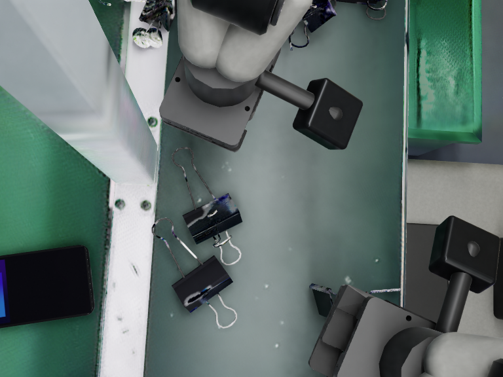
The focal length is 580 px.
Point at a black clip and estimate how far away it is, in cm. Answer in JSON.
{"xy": [200, 286], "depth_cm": 55.2}
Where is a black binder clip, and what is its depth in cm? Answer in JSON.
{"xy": [206, 214], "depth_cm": 56.8}
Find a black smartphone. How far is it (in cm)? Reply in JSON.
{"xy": [59, 269], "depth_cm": 56.0}
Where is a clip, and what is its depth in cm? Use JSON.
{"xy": [149, 36], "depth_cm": 58.9}
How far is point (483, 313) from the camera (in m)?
1.14
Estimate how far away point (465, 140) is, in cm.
108.9
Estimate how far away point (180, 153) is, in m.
0.59
